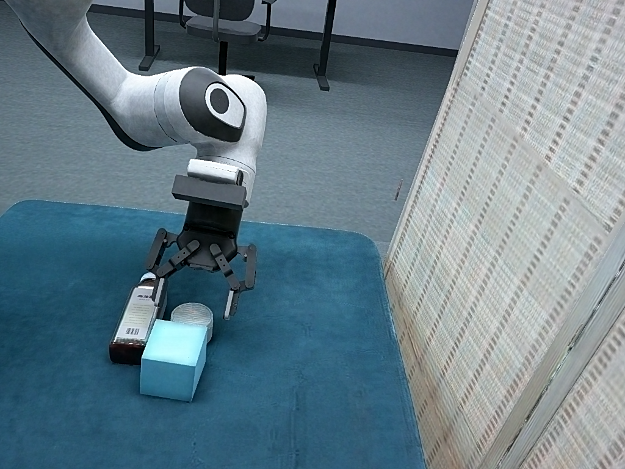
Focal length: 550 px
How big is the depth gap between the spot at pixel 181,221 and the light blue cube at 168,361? 39.8 cm
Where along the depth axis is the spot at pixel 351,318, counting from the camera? 90.0 cm
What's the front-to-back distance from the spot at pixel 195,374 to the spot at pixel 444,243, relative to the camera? 19.7 cm
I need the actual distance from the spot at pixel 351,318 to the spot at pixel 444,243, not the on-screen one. 19.4 cm
